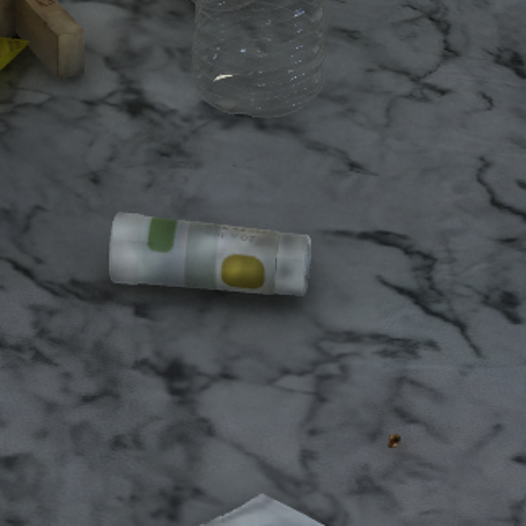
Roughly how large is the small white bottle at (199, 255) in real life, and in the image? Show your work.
True size: about 7.5 cm
Endpoints: (109, 246), (274, 263)
Apparent size = sqrt((274 - 109)^2 + (263 - 246)^2) = 166 px
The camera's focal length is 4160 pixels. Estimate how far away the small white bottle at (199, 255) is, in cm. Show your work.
Depth = focal length * true size / apparent size = 4160 * 7.5 / 166 = 188.0 cm
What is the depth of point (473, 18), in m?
2.116
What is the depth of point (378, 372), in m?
1.844
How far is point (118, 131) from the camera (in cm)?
202.3
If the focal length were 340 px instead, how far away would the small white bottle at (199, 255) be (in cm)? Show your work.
Depth = focal length * true size / apparent size = 340 * 7.5 / 166 = 15.4 cm
